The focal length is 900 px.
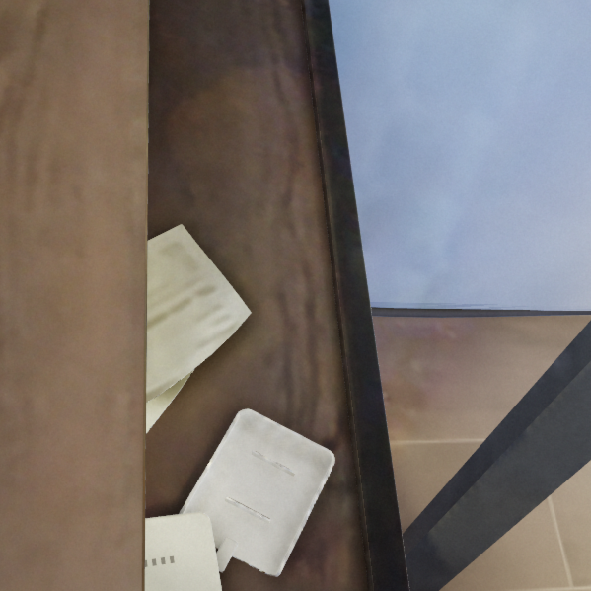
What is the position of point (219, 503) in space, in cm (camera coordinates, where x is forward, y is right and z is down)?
(39.5, -3.3, 9.1)

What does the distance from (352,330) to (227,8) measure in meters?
0.244

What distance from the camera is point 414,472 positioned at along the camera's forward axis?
112.0cm

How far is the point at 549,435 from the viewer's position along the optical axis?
688 mm

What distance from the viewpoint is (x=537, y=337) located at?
1276mm

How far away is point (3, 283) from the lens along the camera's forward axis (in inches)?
11.67

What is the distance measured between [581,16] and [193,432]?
654 millimetres

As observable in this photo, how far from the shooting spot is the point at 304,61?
1.858ft

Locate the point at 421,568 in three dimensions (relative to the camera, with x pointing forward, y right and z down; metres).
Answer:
(0.959, 0.136, 0.295)

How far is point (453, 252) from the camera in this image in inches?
44.85

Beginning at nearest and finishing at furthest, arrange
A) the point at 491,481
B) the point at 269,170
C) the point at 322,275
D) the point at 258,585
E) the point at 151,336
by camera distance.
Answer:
1. the point at 258,585
2. the point at 151,336
3. the point at 322,275
4. the point at 269,170
5. the point at 491,481

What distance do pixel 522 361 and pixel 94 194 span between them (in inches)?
39.78

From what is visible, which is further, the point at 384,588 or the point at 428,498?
the point at 428,498

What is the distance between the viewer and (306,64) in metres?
0.565

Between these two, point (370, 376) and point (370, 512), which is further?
point (370, 376)

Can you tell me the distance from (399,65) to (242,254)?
1.595 feet

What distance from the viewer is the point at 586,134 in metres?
1.002
